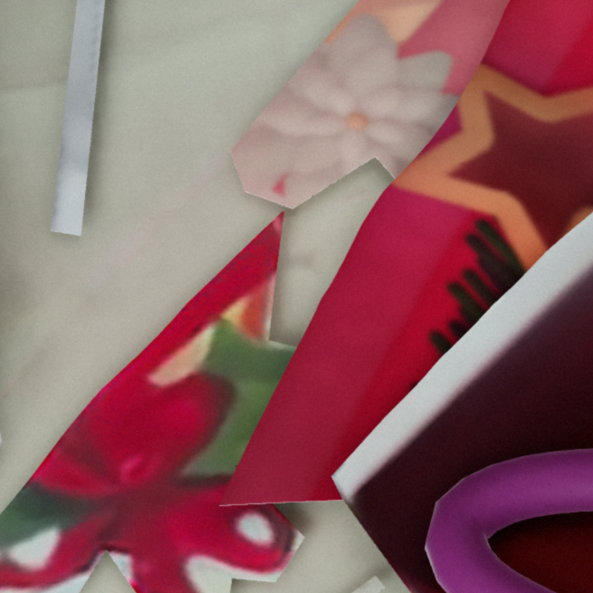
Of the surface at (525, 482) and the thin white paper strip @ (78, 126), the camera is closer to the surface at (525, 482).
The surface at (398, 379) sits 411 mm from the camera.
Looking through the camera, the surface at (124, 408) is about 423 mm away.
